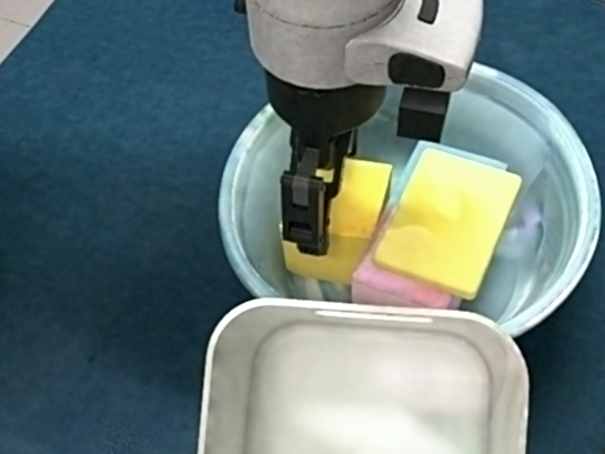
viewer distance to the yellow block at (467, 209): 0.634 meters
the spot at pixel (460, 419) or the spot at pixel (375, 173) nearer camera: the spot at pixel (460, 419)
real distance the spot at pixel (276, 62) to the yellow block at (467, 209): 0.196 meters
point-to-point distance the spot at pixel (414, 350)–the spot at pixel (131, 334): 0.238 meters
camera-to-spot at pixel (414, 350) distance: 0.555 meters
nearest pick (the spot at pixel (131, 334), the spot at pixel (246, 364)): the spot at pixel (246, 364)
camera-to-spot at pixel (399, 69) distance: 0.497 meters
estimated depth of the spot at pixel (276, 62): 0.508 meters
